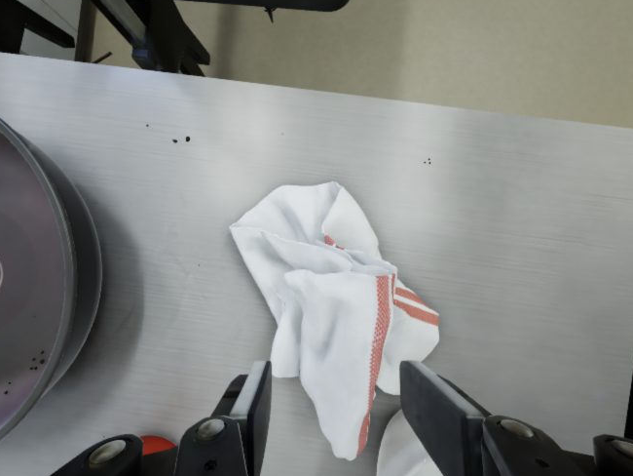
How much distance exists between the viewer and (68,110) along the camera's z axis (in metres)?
0.212

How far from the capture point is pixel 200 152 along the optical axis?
8.65 inches

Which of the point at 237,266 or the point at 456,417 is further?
the point at 237,266

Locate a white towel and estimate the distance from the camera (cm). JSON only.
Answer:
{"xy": [336, 312], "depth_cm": 15.6}

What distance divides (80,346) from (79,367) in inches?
1.98

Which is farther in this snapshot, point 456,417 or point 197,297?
point 197,297

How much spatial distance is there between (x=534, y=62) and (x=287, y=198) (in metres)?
1.664

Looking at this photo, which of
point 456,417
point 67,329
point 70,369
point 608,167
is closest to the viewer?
point 456,417

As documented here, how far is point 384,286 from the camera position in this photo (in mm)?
148

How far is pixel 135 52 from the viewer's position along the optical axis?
0.212 meters

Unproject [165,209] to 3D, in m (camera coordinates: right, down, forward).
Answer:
(-0.152, -0.029, 0.218)

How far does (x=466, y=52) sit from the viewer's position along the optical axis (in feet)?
3.879

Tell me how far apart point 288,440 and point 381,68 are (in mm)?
1426

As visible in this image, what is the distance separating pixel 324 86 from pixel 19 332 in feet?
4.258

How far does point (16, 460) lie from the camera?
0.688 ft

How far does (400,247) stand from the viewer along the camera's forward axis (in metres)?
0.232

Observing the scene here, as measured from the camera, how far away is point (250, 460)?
2.24 inches

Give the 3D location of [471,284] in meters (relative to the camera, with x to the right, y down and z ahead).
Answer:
(0.147, 0.045, 0.236)
